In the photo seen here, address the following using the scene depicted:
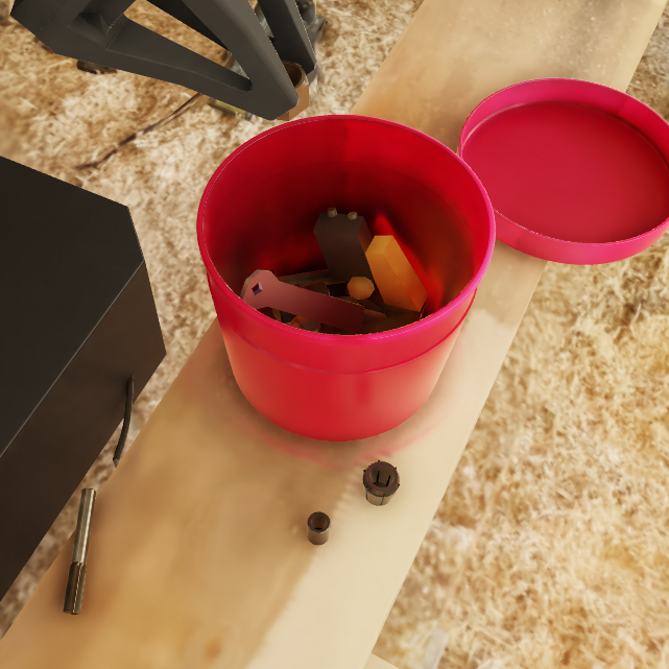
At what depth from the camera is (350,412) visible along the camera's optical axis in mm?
359

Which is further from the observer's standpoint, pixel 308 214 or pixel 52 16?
pixel 308 214

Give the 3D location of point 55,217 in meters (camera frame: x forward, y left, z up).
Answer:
(1.022, 0.336, 0.141)

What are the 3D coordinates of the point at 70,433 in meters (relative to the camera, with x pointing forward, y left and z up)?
(0.980, 0.307, -0.115)

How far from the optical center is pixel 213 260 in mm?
365

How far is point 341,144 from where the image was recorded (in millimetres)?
378

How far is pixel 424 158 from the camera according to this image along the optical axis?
1.208 ft

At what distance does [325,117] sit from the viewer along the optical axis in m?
0.367

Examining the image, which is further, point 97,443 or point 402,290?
point 97,443

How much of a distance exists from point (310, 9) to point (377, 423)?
4.250 ft

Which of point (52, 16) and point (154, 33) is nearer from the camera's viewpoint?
point (52, 16)

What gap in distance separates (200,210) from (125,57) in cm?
7.7

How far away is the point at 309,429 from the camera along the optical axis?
14.88 inches

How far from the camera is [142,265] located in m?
0.992

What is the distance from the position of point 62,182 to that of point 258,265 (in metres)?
0.720

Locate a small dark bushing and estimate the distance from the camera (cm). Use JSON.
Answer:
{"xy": [391, 475], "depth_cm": 36.7}

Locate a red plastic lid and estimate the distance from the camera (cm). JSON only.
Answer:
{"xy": [586, 198], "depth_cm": 47.3}

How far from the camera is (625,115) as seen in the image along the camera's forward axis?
1.647 ft

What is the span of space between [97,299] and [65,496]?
0.258 meters
